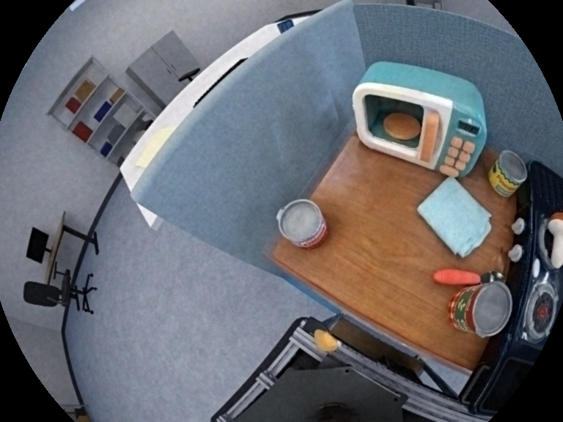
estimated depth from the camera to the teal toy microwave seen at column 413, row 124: 25 centimeters
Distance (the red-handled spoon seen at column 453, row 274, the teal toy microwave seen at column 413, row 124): 23 centimeters
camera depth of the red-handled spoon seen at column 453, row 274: 21 centimeters
